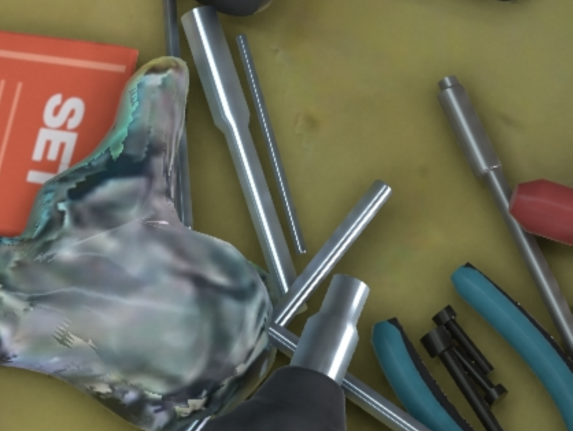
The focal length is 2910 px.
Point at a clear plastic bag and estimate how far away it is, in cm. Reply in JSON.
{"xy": [92, 232], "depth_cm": 111.6}
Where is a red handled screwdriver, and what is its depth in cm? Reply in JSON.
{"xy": [555, 220], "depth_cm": 113.8}
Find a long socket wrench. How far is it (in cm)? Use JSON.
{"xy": [215, 85], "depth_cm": 116.5}
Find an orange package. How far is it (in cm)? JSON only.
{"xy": [19, 100], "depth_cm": 115.3}
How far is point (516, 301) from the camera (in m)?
1.153
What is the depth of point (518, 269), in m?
1.158
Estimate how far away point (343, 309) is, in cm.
110.6
